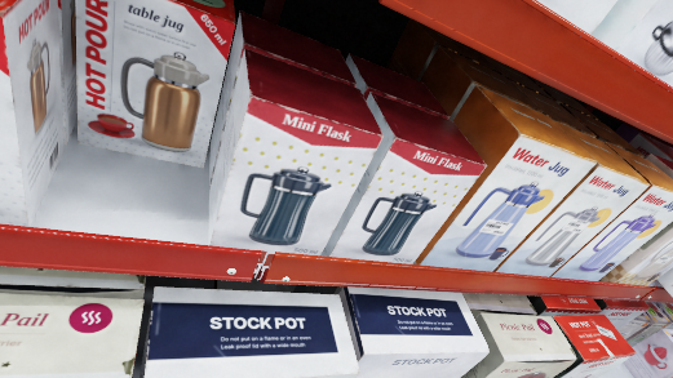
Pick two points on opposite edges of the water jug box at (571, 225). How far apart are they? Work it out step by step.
True span ~ 23.7 cm
Opposite edges: (552, 273), (605, 143)
Apparent span = sqrt((605 - 552)**2 + (273 - 143)**2) = 140 px
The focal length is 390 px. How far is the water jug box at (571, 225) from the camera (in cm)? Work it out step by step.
Distance from the camera = focal length * true span / apparent span = 390 * 23.7 / 140 = 66.0 cm
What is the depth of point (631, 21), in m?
0.366
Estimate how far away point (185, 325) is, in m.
0.450
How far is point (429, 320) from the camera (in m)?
0.640
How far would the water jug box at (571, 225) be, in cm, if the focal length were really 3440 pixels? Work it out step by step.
Distance from the camera = focal length * true span / apparent span = 3440 * 23.7 / 140 = 582.3 cm
